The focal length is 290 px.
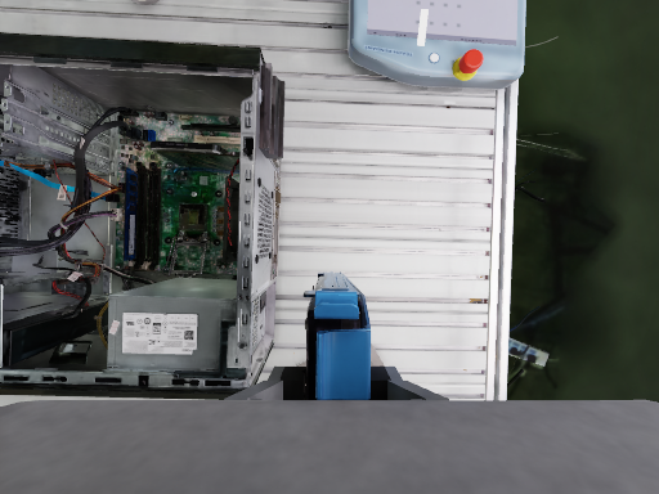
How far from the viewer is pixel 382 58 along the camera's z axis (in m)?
0.425

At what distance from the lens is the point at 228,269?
1.486 feet

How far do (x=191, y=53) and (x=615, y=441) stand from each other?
0.385 metres

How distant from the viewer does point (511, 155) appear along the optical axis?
0.481m

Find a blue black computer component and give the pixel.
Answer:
(332, 293)

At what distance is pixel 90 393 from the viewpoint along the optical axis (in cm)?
29.4

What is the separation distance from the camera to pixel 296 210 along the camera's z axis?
47.1 centimetres

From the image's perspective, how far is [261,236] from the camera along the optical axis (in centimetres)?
33.6

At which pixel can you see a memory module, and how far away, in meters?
(129, 180), 0.420 meters

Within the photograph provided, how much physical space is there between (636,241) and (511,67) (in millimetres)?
1447

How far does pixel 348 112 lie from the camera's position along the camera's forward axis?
1.545 ft

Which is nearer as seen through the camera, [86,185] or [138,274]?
[86,185]

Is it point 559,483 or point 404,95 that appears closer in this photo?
point 559,483

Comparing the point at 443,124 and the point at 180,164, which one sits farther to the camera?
the point at 443,124

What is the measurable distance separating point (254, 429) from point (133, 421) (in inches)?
1.23

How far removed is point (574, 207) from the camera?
1308 millimetres

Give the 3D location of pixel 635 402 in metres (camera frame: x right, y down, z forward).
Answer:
(0.087, 0.044, 0.082)

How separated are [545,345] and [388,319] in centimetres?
125.8

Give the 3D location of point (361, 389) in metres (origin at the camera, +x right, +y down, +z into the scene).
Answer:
(0.012, 0.054, 0.110)
